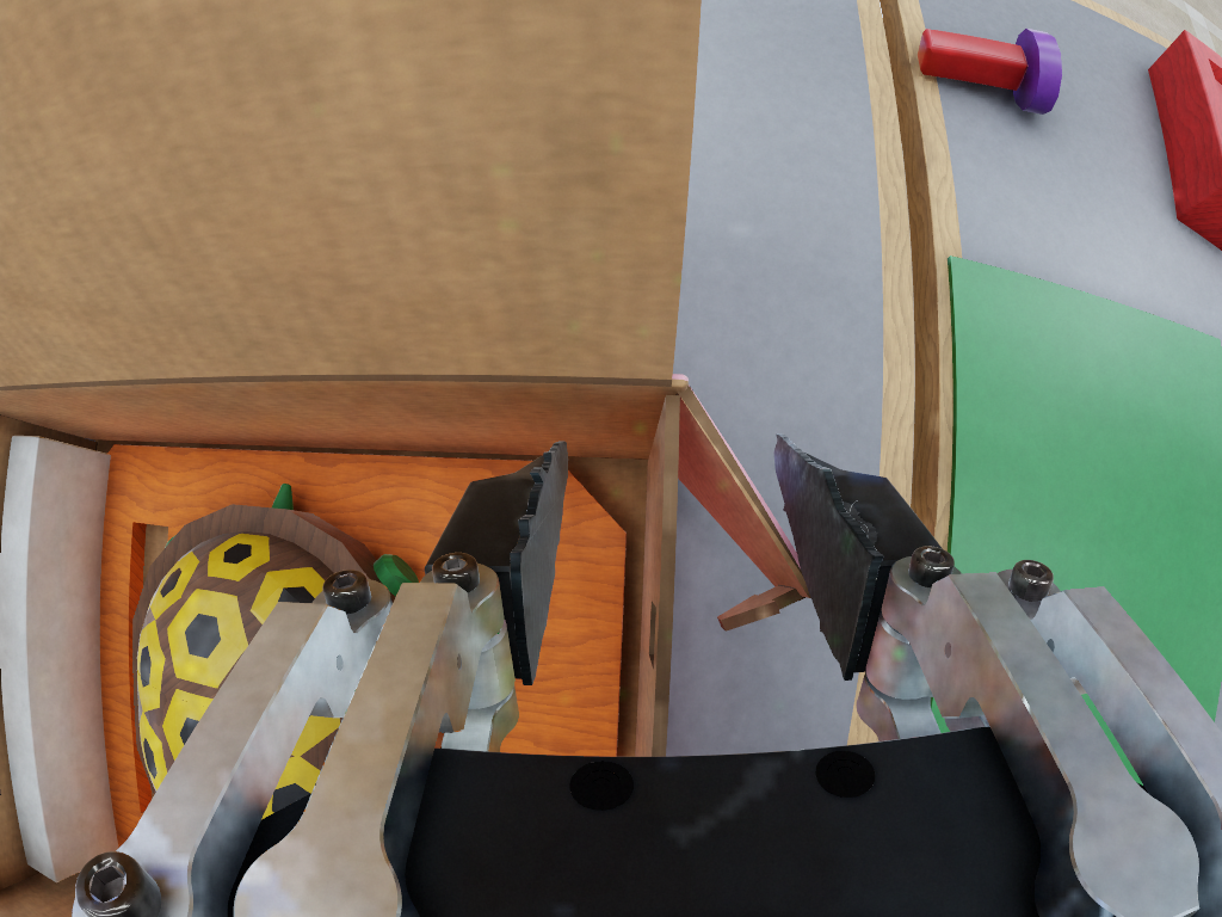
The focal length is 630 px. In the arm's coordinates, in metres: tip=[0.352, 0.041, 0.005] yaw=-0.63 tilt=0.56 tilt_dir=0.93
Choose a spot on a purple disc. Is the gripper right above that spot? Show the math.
Purple disc: pixel (1040, 55)
Where the gripper would land: (661, 482)
Offset right in the image ≈ 0.163 m
Offset up in the image ≈ 0.168 m
Image right, in the arm's axes = (cos(yaw), sin(yaw)) = (cos(-0.63), sin(-0.63)) = (0.808, -0.589)
Image up, in the arm's axes = (-sin(yaw), cos(yaw)) = (0.589, 0.808)
Move = offset right × image right + offset up × image up = 0.163 × (0.808, -0.589) + 0.168 × (0.589, 0.808) = (0.231, 0.040) m
Goal = tip + move = (0.352, 0.041) + (0.231, 0.040) = (0.583, 0.081) m
Length of the move = √(0.231² + 0.040²) = 0.234 m
Lined up (within 0.02 m)? 0.234 ≥ 0.02, so no
